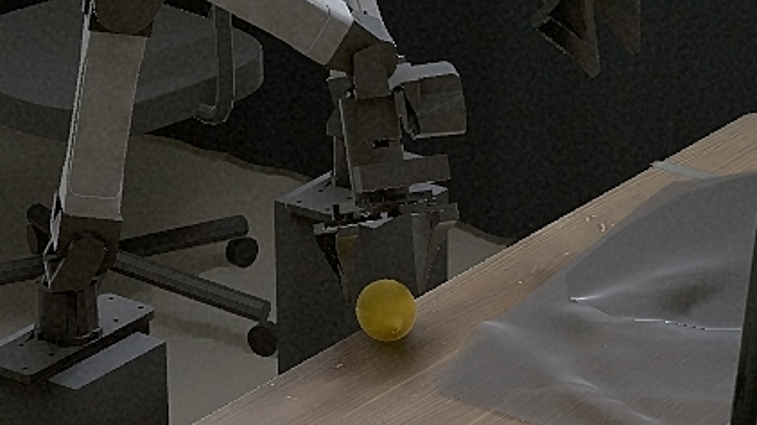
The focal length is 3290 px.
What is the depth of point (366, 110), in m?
3.27
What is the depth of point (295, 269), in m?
3.72
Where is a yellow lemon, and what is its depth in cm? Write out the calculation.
Pixel: (393, 303)
Opposite edges: (355, 310), (416, 310)
Size in the image = 416 - 355 = 61 px
Physical size: about 6.2 cm
Distance from the camera = focal length * physical size / size in the image = 3290 * 6.2 / 61 = 334.4 cm
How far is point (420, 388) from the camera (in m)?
3.24
